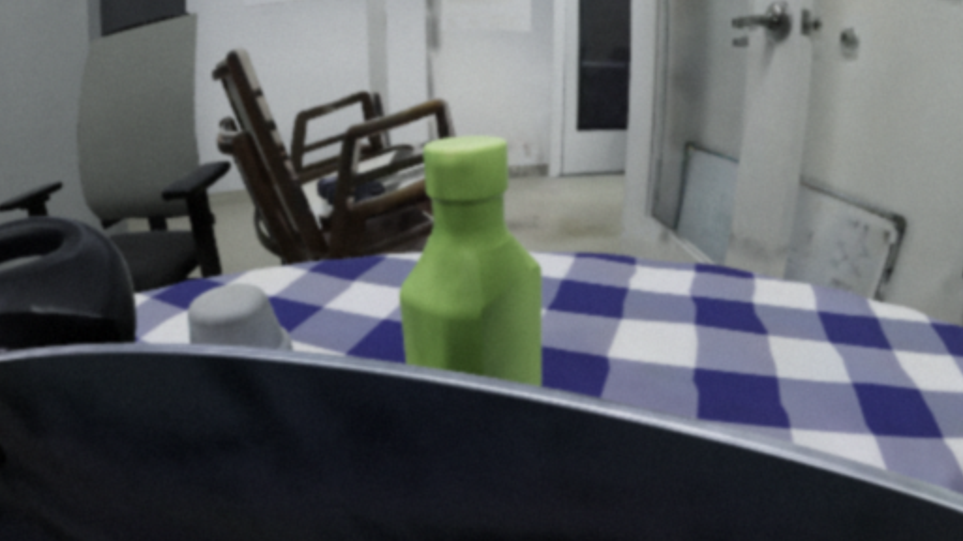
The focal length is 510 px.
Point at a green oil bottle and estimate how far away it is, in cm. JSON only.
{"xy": [460, 305], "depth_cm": 12.9}
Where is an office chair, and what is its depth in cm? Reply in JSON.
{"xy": [151, 55], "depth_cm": 108.2}
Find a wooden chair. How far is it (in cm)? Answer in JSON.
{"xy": [243, 151], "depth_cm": 88.7}
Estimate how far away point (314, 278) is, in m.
0.34
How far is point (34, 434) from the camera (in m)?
0.06
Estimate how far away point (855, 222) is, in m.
1.07
